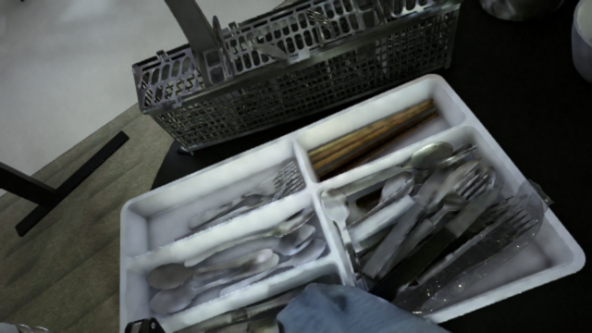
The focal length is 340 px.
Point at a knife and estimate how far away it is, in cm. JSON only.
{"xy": [418, 263], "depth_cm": 36.5}
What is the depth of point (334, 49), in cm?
44.0
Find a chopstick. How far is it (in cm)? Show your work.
Pixel: (363, 141)
Opposite edges: (313, 167), (433, 102)
Size in the image = √((433 - 313)² + (167 - 102)²) = 136 px
Real size ≈ 19.8 cm
Depth = focal length · real size / size in the image = 340 · 19.8 / 136 = 49.5 cm
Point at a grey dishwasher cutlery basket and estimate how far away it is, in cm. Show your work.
Pixel: (154, 69)
Opposite edges: (134, 76), (417, 76)
Size in the image = 417 - 134 = 283 px
Real size ≈ 42.7 cm
Depth = focal length · real size / size in the image = 340 · 42.7 / 283 = 51.3 cm
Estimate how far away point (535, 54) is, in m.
0.495
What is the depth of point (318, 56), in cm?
44.4
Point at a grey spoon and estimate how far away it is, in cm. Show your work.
Pixel: (428, 158)
Opposite edges: (345, 196), (452, 146)
Size in the image = √((452 - 345)² + (196 - 146)²) = 118 px
Real size ≈ 15.0 cm
Depth = focal length · real size / size in the image = 340 · 15.0 / 118 = 43.2 cm
